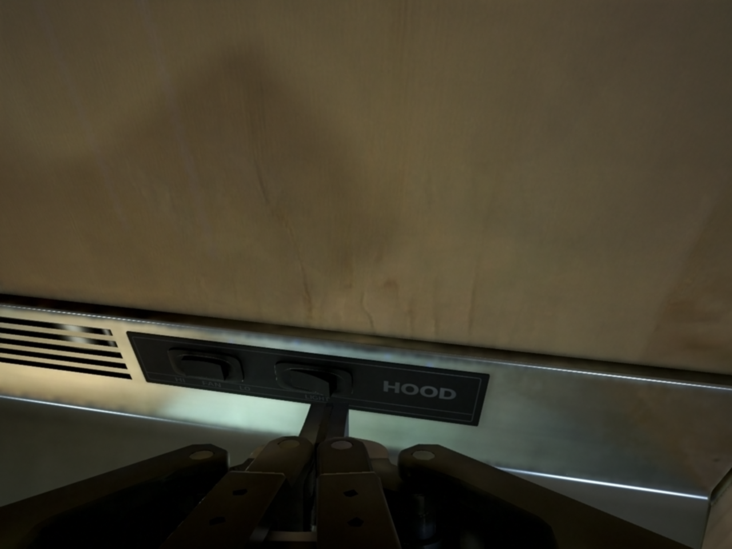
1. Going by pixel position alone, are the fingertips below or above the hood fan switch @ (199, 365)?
The fingertips appear below the hood fan switch @ (199, 365) in the image.
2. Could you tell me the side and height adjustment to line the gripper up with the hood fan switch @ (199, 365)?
Slide 5.6 centimetres to the left and 1.5 centimetres up.
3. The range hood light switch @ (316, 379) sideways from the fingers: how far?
About 0.7 centimetres to the left, I think.
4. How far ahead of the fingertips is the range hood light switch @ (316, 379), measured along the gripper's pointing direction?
That'd be 2.6 centimetres.
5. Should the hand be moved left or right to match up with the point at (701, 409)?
The answer is right.
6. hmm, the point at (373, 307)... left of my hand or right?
Right, no doubt.
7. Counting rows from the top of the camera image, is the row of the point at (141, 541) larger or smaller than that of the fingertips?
The row number is larger for the point at (141, 541).
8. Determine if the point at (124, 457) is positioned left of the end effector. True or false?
true
